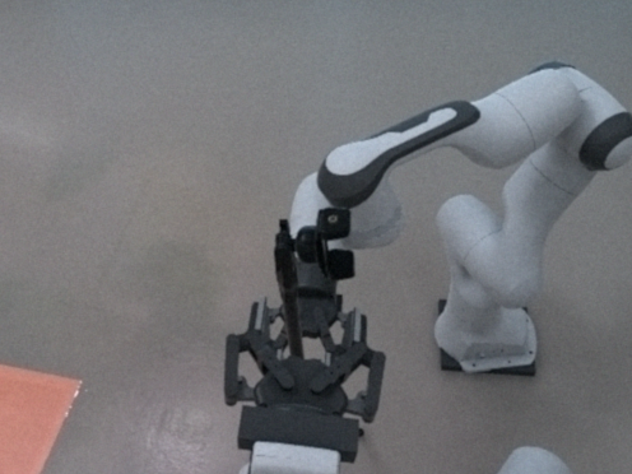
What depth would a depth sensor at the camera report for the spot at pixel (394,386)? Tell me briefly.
The spot at pixel (394,386) sits 1.56 meters from the camera.

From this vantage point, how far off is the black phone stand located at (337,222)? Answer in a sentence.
From the lens, the black phone stand located at (337,222) is about 0.66 meters away.

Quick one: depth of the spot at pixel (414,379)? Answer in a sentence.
By my estimate, the spot at pixel (414,379) is 1.57 meters from the camera.

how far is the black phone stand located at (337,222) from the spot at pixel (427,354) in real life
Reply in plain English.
Straight-line distance, the spot at pixel (427,354) to the black phone stand located at (337,222): 1.01 meters.

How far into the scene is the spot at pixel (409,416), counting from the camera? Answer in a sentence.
The distance from the camera to the spot at pixel (409,416) is 1.52 meters.

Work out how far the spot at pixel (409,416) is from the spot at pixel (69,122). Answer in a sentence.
The spot at pixel (409,416) and the spot at pixel (69,122) are 1.37 meters apart.

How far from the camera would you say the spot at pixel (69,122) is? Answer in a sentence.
The distance from the camera to the spot at pixel (69,122) comes out to 2.11 meters.

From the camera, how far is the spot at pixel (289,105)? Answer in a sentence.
The estimated depth of the spot at pixel (289,105) from the camera is 2.12 meters.

